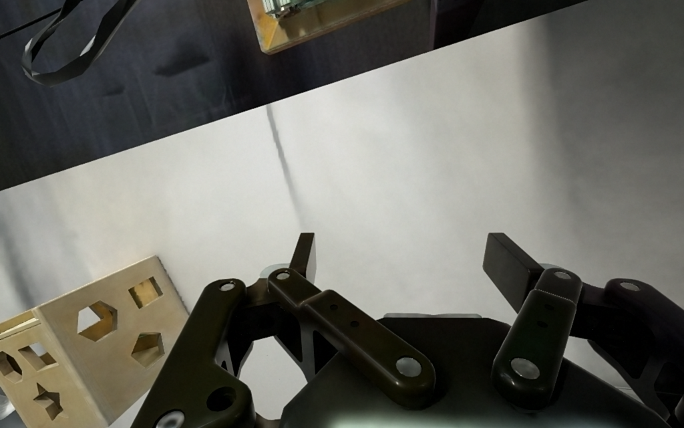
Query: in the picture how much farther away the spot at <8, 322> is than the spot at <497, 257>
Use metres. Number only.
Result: 0.225
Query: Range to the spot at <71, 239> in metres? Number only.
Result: 0.464
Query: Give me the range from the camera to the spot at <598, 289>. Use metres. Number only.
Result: 0.111
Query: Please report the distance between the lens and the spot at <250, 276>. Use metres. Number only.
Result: 0.394
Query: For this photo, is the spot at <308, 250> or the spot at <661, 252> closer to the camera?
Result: spot at <308, 250>
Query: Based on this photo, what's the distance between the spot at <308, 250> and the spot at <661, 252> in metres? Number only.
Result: 0.326
